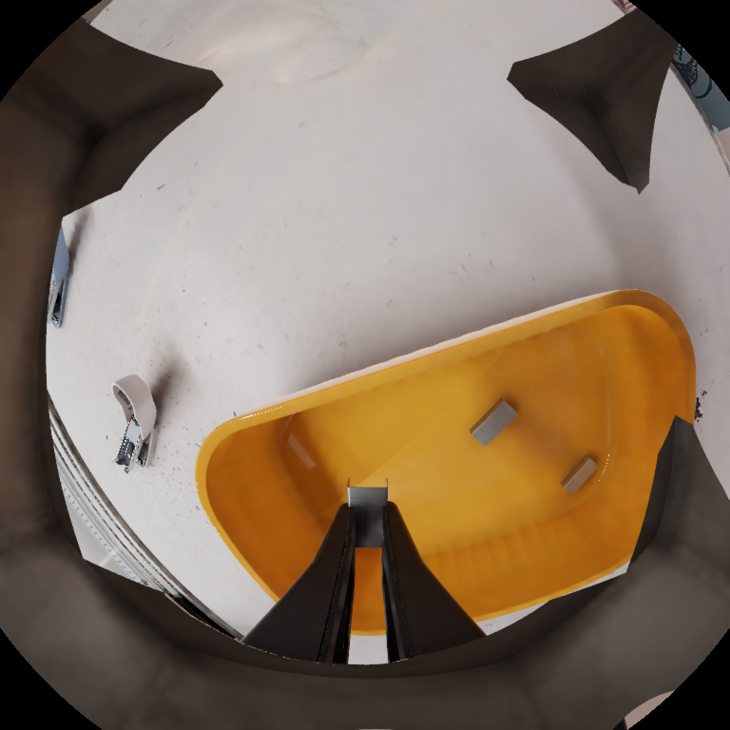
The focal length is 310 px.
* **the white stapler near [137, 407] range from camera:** 156 mm
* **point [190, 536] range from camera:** 234 mm
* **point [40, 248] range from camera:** 9 mm
